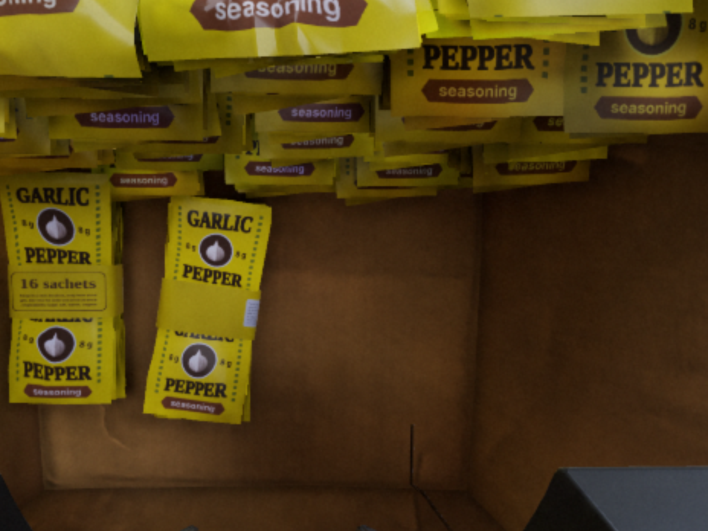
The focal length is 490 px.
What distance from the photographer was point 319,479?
366 millimetres

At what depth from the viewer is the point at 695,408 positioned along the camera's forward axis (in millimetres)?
255

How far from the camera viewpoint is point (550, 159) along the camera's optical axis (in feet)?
0.893

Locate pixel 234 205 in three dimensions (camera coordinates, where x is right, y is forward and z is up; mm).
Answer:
(-86, 309, 38)

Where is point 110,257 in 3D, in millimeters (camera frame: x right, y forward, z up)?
(-162, 287, 5)

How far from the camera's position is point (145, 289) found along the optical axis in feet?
1.089

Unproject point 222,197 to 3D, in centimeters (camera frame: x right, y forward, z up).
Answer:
(-10.5, 34.6, 4.9)

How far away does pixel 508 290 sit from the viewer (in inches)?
14.48

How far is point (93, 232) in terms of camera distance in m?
0.278

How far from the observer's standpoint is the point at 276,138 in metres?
0.252

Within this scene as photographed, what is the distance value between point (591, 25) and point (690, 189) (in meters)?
0.119

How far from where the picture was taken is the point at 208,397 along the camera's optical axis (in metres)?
0.304

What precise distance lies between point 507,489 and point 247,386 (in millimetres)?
191

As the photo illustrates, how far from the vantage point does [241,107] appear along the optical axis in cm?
19.3
